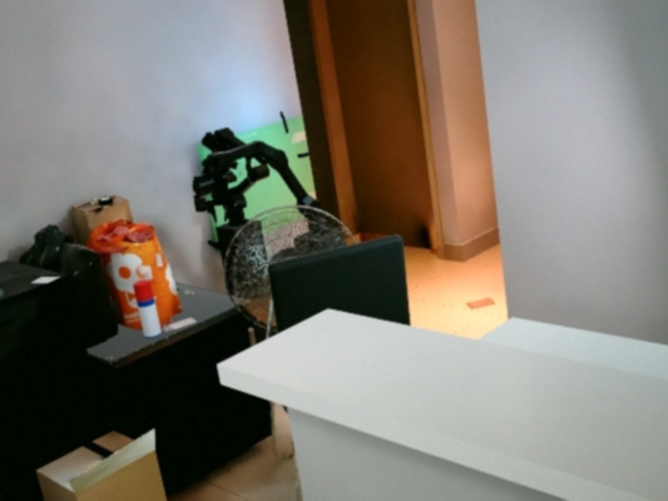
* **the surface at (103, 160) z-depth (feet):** 12.0
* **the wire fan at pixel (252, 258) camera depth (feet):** 10.3
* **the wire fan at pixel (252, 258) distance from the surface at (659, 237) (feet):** 4.5
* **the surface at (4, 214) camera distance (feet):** 11.1
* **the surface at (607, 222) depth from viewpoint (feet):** 10.6
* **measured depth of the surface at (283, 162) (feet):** 11.2
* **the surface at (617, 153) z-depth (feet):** 10.2
